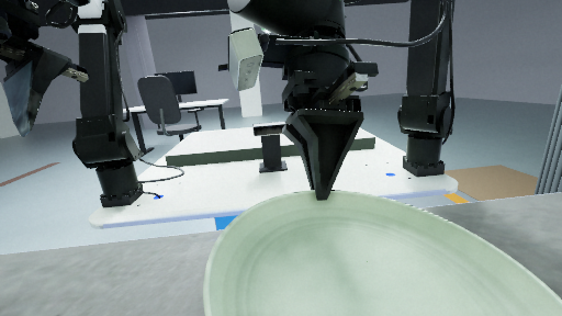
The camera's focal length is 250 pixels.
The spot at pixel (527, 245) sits 29.5 cm from the camera.
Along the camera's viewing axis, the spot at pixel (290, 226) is 21.7 cm out.
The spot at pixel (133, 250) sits 34.4 cm from the camera.
